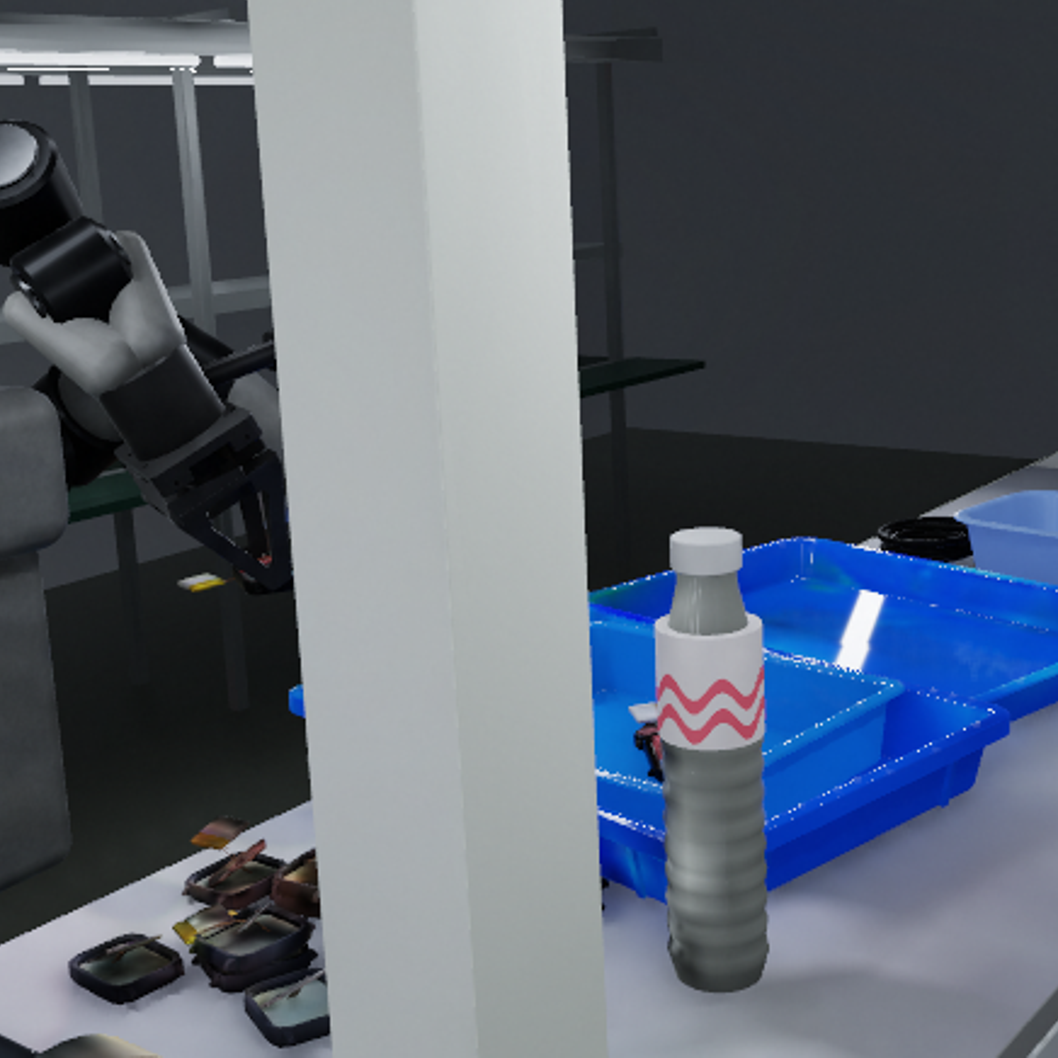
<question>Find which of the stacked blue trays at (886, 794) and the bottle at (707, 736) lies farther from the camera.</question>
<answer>the stacked blue trays</answer>
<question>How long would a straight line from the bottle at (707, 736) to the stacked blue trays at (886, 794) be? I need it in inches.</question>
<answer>7.4 in</answer>
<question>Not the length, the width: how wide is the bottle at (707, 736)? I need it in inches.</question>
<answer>1.5 in</answer>
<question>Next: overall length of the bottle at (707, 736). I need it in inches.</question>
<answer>6.7 in</answer>
